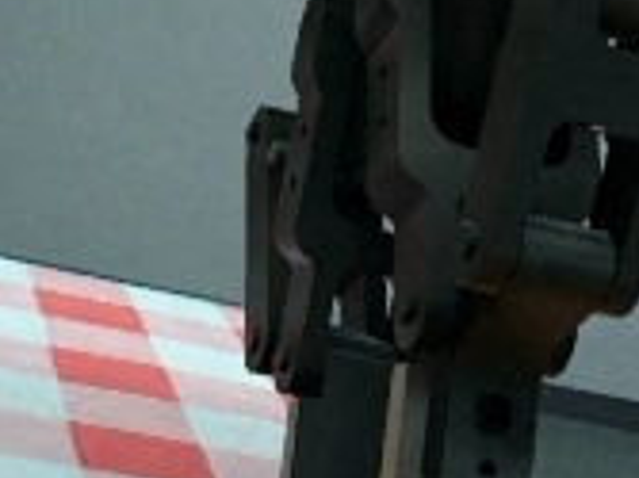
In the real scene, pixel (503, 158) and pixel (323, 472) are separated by 3 inches, point to point.
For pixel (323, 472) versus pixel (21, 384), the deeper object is pixel (21, 384).
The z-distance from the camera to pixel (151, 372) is 22 inches.
